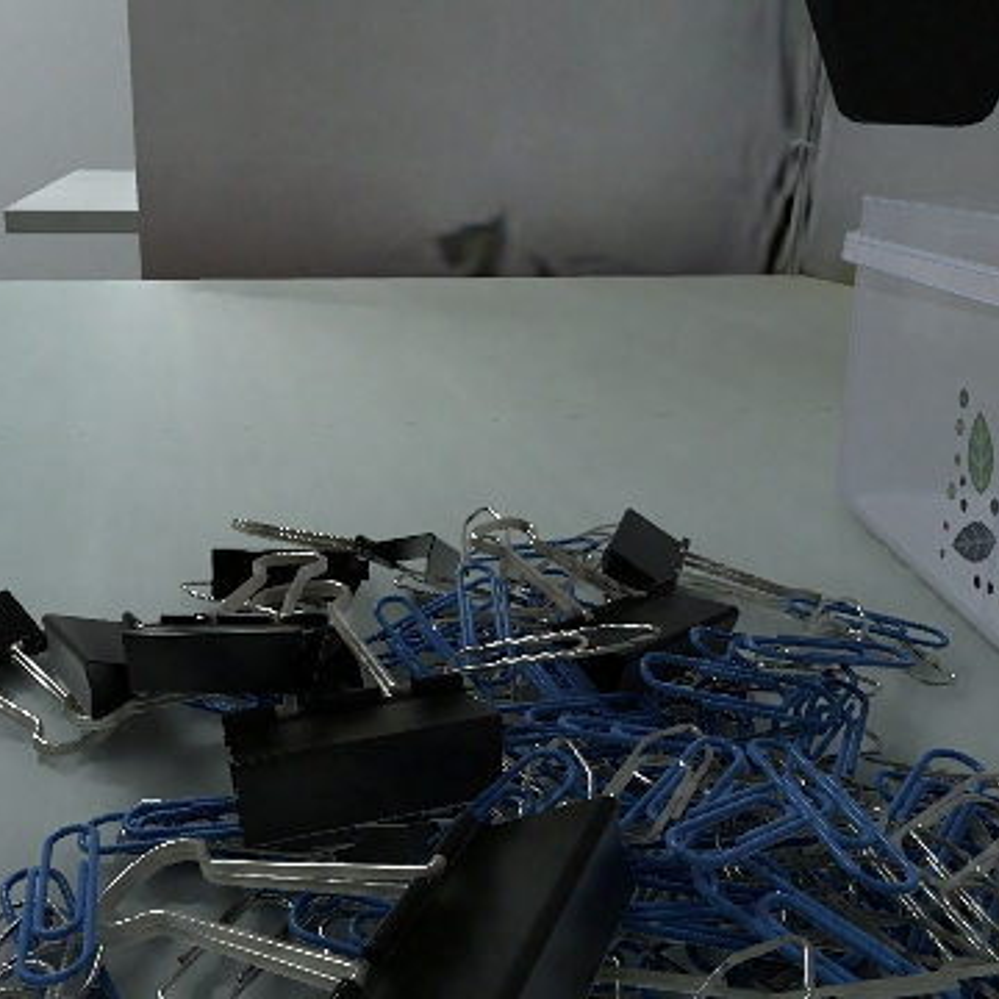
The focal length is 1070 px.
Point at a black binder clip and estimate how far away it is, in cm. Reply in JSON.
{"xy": [536, 914], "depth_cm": 9.1}
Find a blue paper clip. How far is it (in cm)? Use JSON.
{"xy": [90, 917], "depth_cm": 11.1}
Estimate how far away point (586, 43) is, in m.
0.678
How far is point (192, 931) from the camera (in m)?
0.109
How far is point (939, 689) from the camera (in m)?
0.181
